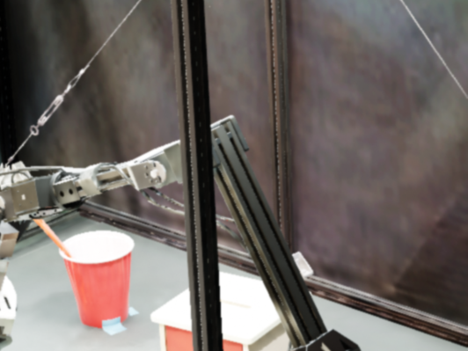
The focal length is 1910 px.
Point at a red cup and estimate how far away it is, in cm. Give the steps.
Location: (104, 276)
Opposite edges: (92, 231), (115, 318)
Size in the image = sqrt((115 - 92)**2 + (318 - 231)**2) = 90 px
Actual size ~ 12.9 cm
Depth = focal length * actual size / size in the image = 1910 * 12.9 / 90 = 273.8 cm
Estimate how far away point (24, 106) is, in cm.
308.0
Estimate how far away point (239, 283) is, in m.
2.48
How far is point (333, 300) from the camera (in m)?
2.65
